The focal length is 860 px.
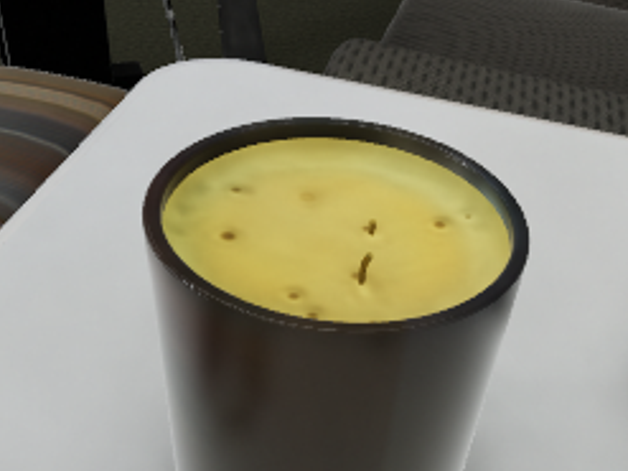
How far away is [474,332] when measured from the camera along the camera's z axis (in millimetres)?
184

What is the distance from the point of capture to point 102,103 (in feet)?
1.882

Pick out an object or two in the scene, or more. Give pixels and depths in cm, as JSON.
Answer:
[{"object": "dark cylindrical container", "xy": [288, 467], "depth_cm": 19.8}]

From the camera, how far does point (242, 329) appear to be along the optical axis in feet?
0.581

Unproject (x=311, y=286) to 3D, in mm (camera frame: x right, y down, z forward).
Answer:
(0, 12, 197)

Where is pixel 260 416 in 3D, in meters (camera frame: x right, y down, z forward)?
(-0.011, 0.040, 0.191)

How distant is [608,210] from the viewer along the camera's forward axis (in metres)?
0.403

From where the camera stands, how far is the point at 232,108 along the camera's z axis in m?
0.458

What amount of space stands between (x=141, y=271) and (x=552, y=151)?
223 mm

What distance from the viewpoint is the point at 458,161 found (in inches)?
9.07

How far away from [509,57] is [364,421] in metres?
0.992

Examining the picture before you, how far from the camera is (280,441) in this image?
0.193m

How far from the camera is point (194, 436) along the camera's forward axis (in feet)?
0.697
